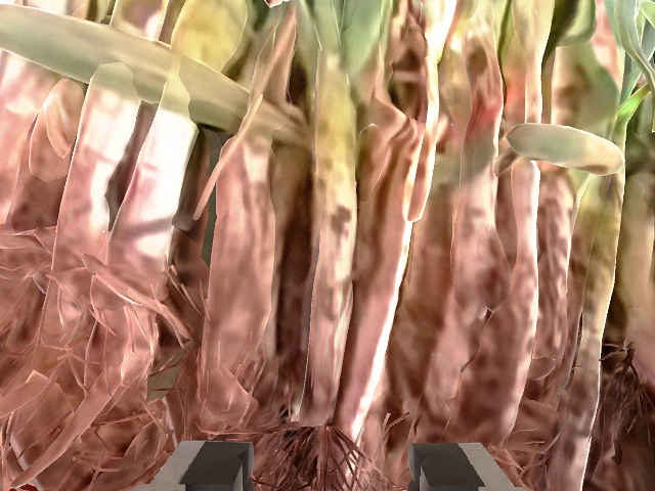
> what depth is pixel (330, 21) at
Give it in meters.
That's 0.213m.
> What's the depth of the green onion @ (332, 341) in this frame (meters)?
I'd say 0.200m.
> How far away does pixel (116, 408) sit from the point where this was shot (meters)?
I'd say 0.185m.
> Say the depth of pixel (319, 353). Give it in meters.
About 0.198m from the camera.
> What distance separates pixel (166, 484) from the camera (meters)?
That's 0.066m.
> How far away does pixel (167, 101) sit from the point where this was shot (meters)?
It's 0.206m away.
> For this image, determine the depth of pixel (343, 125). Give it in meters.
The depth is 0.207m.
> Find the distance between pixel (52, 226) and the camera. Give it in meters.
Looks like 0.200m.
